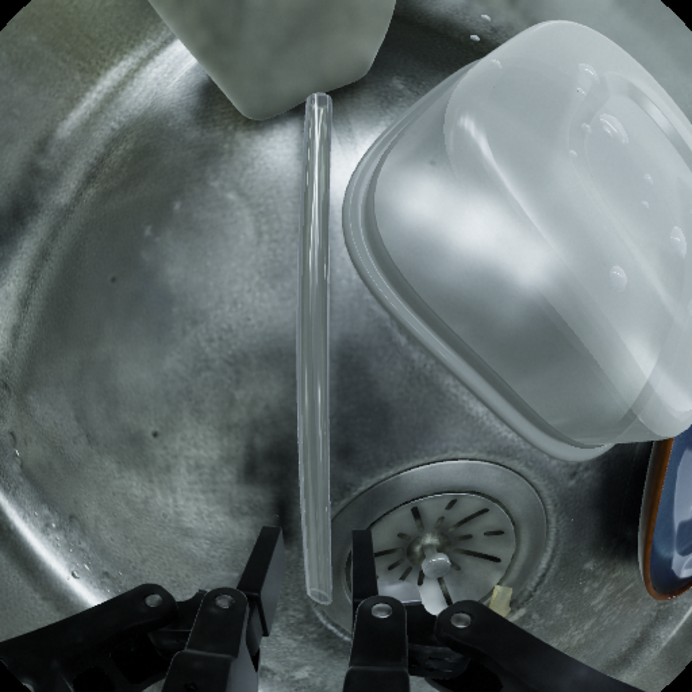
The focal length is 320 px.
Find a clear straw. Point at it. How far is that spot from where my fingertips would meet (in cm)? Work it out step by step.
Where the fingertips would meet: pixel (316, 549), depth ≈ 10.3 cm
Clear straw: pixel (320, 126), depth ≈ 9.8 cm
Forward = object depth − fingertip depth = 9.8 − 10.3 = -0.5 cm
Right of the fingertips ≈ 0.2 cm
Down from the fingertips ≈ -15.5 cm
Straight-line distance = √(forward² + right² + down²) = √((-0.5)² + 0.2² + (-15.5)²) = 15.5 cm
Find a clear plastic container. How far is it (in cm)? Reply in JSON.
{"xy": [511, 239], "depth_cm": 5.6}
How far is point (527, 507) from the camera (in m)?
0.117
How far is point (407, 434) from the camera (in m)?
0.111
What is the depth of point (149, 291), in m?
0.107
